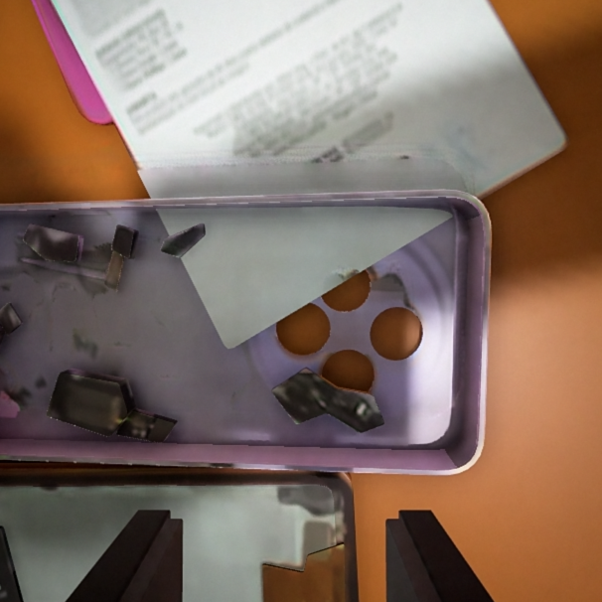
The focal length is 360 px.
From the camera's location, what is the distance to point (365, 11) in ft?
0.364

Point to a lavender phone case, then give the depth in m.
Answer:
(190, 387), 0.126 m

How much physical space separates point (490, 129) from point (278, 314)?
9.0 cm

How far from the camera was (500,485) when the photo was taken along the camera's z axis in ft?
0.401

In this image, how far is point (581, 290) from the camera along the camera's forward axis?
0.378 feet

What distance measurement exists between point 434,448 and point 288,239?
0.274 ft

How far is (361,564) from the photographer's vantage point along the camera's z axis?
0.421 ft

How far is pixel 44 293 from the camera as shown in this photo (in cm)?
12.7

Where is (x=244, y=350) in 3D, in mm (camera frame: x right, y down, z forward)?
(-19, 17, 123)

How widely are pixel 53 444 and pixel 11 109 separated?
12.2 centimetres

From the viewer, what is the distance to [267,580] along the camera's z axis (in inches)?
4.88

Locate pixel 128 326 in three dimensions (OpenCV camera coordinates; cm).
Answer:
(-6.1, 0.9, 12.6)

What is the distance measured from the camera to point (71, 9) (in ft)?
0.381

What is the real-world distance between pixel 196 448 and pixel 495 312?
4.34 inches

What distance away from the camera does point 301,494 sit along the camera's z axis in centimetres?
12.2
